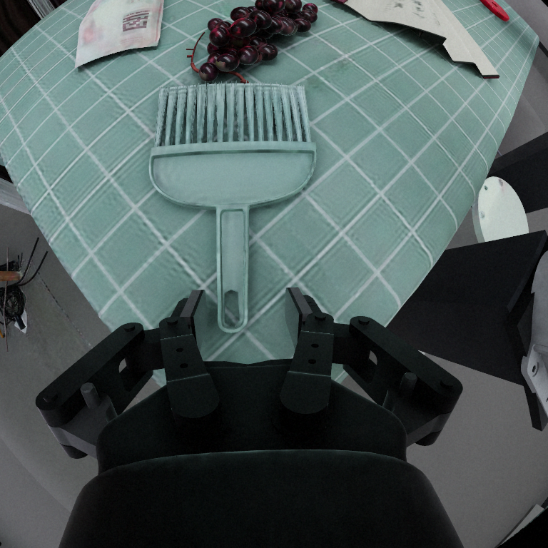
fingertips to the light green utensil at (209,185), full move in tool frame pls
Roughly is fine.
Answer: Left: 2 cm, up: 7 cm, forward: 5 cm.
Robot, how far up or down in your own frame do you need to shift to line up with the surface at (35,105)? Roughly is fine.
Answer: Up: 18 cm.
From the wrist cam's point of view, where is the surface at (104,277) relative to the gripper's aim, horizontally and vertically? Roughly is fine.
Answer: Left: 10 cm, up: 1 cm.
How far do the fingertips need to slide left or right to match up with the surface at (276,235)? Roughly is fine.
Answer: Right: 2 cm.
Which direction along the image's vertical axis must the gripper shift to point at the surface at (276,235)?
Answer: Up.
Gripper needs to go left or right to reach the surface at (35,105)?
Answer: Left.
How far ahead, along the approach direction, is the surface at (104,277) from the gripper fingers? Roughly is fine.
Answer: 3 cm.
